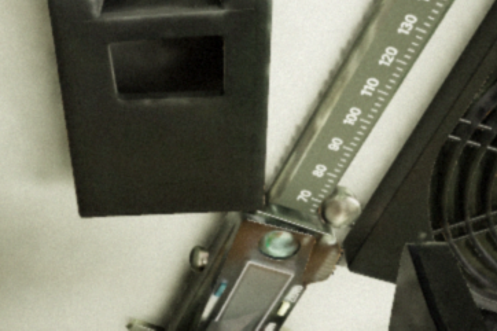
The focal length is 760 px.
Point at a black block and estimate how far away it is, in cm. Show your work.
Pixel: (118, 17)
Opposite edges: (58, 76), (269, 76)
Apparent size = 269 - 58 = 211 px
Actual size ~ 4.5 cm
Depth = focal length * actual size / apparent size = 760 * 4.5 / 211 = 16.2 cm
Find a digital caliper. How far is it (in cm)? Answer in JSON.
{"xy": [231, 275], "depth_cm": 23.0}
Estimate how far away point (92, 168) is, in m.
0.173
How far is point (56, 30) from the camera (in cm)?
15.4
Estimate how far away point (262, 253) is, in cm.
22.7
